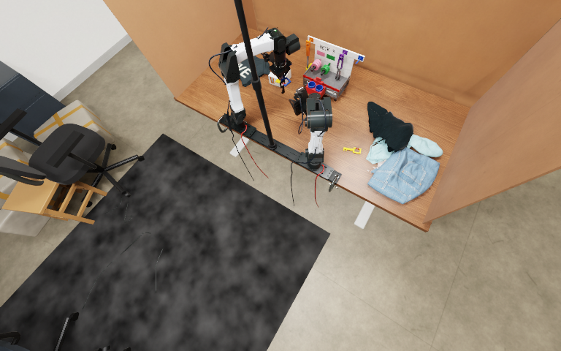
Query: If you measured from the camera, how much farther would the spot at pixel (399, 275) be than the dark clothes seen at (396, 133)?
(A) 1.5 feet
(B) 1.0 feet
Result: (A)
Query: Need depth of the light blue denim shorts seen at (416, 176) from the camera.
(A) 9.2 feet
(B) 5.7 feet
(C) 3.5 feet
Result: (C)
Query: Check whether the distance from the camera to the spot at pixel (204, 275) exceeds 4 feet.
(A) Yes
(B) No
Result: (A)
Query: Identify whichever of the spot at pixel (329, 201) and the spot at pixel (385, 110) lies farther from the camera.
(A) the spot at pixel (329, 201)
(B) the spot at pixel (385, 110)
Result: (A)
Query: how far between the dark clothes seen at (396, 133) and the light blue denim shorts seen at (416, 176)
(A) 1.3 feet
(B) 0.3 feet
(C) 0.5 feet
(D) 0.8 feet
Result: (D)
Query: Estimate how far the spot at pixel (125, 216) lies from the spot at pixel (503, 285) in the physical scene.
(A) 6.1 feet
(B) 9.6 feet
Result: (B)
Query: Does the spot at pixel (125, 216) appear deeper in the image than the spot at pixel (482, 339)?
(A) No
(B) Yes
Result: (B)
